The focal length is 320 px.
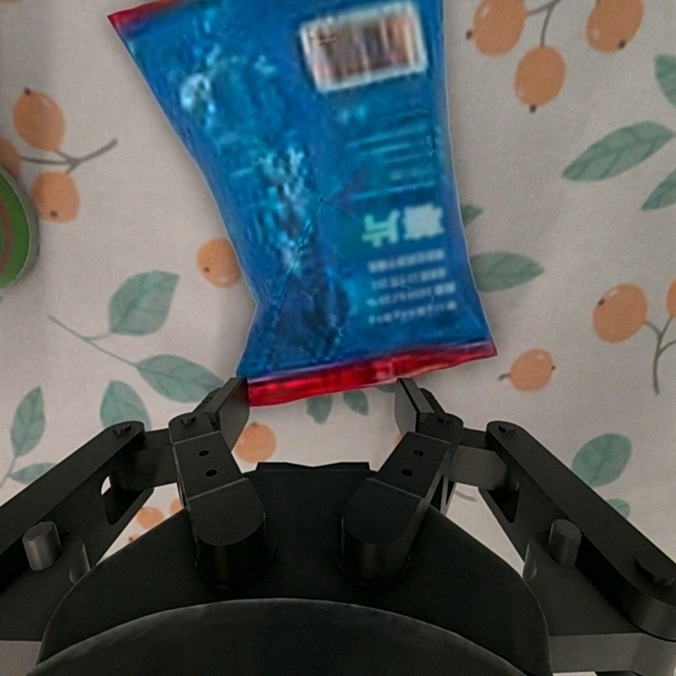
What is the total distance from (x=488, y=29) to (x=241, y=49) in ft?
0.324

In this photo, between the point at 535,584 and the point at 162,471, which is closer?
the point at 535,584

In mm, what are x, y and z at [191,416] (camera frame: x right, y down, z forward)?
(-49, 26, 107)

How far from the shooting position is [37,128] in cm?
14.0

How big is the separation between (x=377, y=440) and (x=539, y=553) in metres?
0.115

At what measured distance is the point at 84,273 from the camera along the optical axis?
15.7cm

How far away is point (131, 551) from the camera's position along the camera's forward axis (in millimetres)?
61

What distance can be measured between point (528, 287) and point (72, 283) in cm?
22.4

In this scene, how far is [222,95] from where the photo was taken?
0.387ft

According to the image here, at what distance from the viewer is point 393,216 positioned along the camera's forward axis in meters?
0.123

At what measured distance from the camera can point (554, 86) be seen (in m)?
0.135

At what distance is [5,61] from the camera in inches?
5.25

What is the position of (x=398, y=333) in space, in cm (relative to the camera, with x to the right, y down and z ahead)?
(2.7, -0.2, 14.2)

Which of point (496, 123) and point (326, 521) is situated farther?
point (496, 123)

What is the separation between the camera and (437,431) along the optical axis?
10.2cm

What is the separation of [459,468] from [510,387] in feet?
0.285

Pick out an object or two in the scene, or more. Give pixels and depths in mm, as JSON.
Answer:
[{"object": "blue snack bag", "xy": [340, 298], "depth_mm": 134}]

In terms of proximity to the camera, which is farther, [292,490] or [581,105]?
[581,105]
